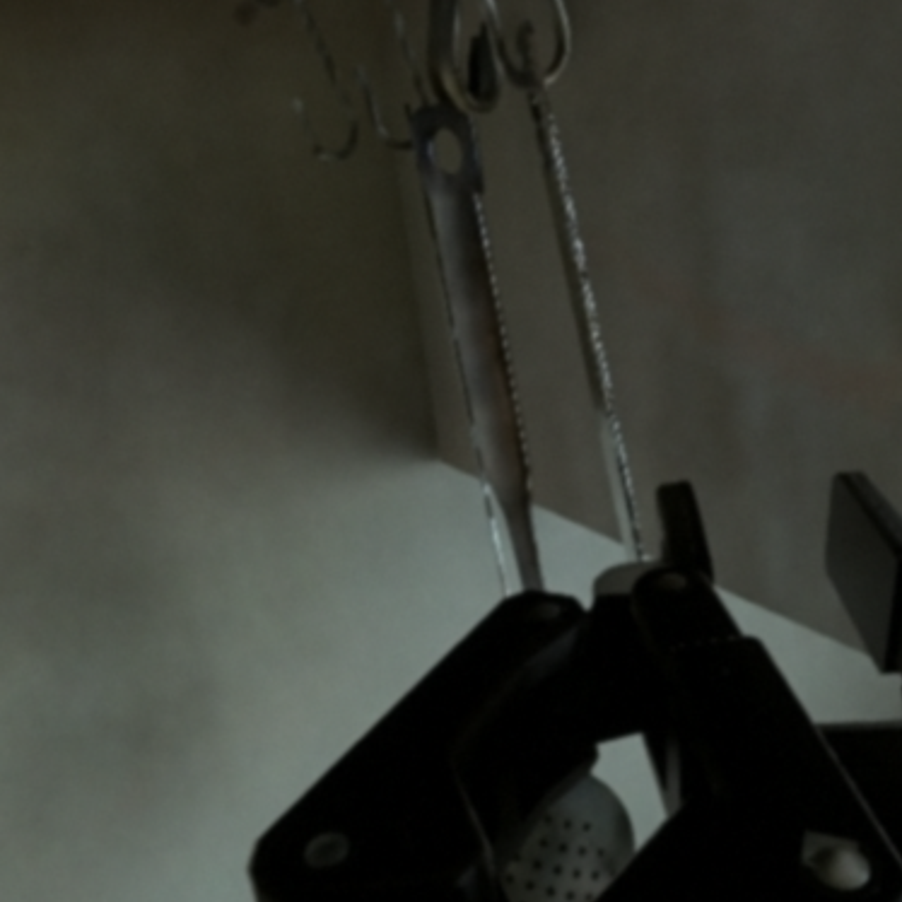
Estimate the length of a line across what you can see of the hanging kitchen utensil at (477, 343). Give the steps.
True size ≈ 13.7 cm
Endpoints: (439, 104), (511, 546)
Size in the image = sqrt((511 - 439)^2 + (546 - 104)^2) = 448 px
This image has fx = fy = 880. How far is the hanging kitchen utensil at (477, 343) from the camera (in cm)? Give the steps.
Distance from the camera = focal length * true size / size in the image = 880 * 13.7 / 448 = 26.9 cm
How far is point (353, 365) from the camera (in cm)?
48.0
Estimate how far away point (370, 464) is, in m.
0.500
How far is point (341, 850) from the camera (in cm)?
8.5
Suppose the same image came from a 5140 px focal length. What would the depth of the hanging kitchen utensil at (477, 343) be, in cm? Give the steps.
Distance from the camera = focal length * true size / size in the image = 5140 * 13.7 / 448 = 157.2 cm
